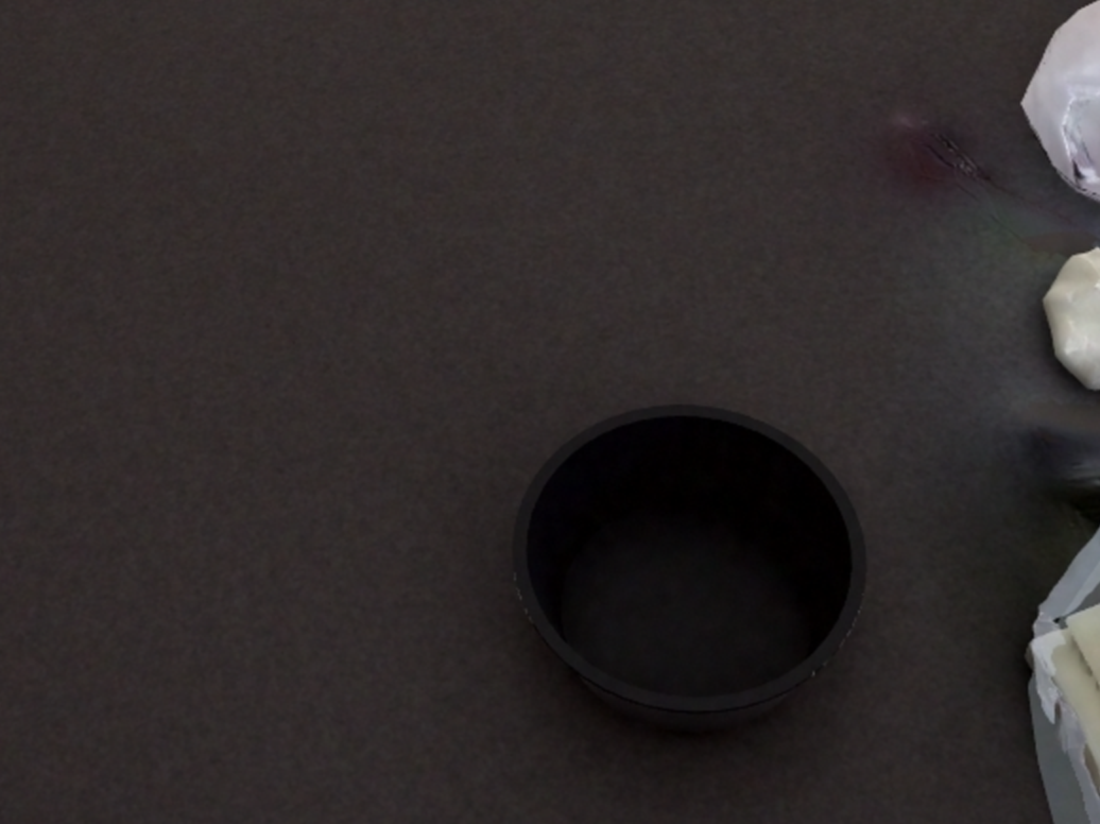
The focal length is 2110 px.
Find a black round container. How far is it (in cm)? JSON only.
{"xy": [715, 543], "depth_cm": 111.3}
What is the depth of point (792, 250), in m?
1.235
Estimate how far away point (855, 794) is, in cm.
101.8
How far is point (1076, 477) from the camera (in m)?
1.113
